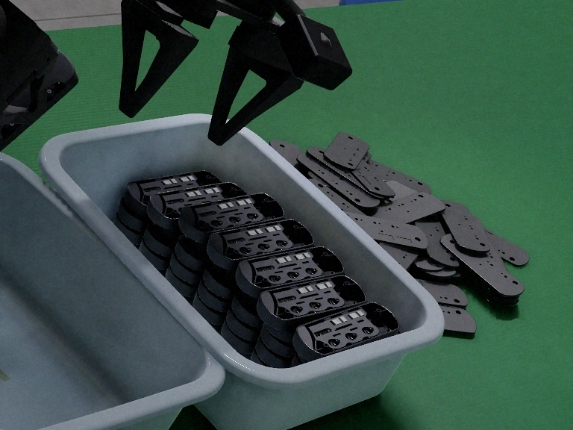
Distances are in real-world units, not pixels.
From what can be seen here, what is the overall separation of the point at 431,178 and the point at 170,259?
0.343m

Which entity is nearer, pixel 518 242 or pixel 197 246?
pixel 197 246

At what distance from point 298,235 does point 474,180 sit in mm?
341

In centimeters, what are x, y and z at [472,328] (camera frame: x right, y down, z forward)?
(15.0, 9.2, 133.8)

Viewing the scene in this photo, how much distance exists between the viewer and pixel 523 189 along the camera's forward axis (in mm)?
1564

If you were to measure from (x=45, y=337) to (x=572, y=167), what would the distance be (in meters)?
0.666

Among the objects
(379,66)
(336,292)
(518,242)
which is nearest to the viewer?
(336,292)

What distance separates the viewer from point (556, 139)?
1671mm

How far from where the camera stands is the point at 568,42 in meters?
1.878

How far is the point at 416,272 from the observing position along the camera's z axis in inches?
54.70

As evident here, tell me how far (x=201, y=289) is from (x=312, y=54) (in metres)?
0.227

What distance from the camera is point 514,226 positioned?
4.932ft

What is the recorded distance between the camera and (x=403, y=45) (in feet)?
5.692

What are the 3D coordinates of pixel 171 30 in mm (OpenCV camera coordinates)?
(-76, -123, 1105)

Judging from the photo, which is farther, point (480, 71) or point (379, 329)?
point (480, 71)

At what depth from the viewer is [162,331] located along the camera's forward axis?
1110 millimetres

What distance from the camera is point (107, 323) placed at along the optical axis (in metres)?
1.140

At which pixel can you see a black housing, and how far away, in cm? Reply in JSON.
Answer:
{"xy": [290, 304], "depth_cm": 117.5}

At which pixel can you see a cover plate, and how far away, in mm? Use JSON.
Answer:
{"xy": [491, 278], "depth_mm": 1383}
